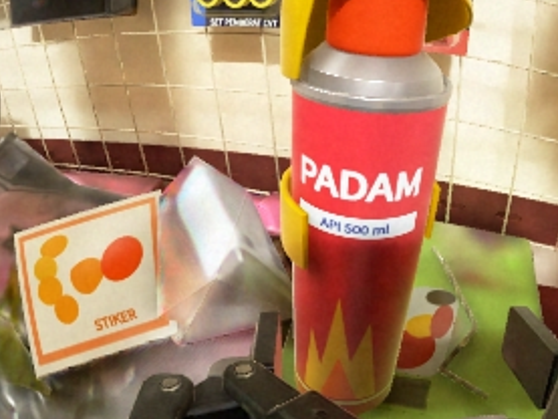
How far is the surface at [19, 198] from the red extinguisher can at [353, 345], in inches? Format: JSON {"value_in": 13.4}
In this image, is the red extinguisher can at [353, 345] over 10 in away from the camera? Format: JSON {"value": false}
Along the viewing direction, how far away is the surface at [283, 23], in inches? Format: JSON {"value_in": 5.5}
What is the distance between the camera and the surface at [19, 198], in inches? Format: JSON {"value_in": 15.1}
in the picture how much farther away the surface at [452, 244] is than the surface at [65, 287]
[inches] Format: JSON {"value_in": 2.5}
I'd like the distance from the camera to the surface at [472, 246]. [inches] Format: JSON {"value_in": 13.3}
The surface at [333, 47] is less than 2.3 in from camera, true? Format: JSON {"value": false}
